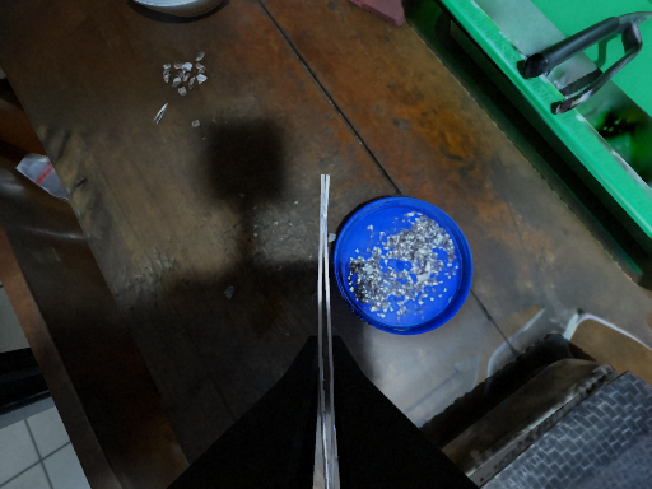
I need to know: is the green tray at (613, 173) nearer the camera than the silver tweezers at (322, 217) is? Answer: Nope.
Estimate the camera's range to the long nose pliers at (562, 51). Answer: Approx. 14.5 centimetres.
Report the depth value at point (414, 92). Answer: Approx. 19.5 centimetres.
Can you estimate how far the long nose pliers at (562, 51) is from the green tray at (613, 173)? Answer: Approx. 7.1 centimetres.
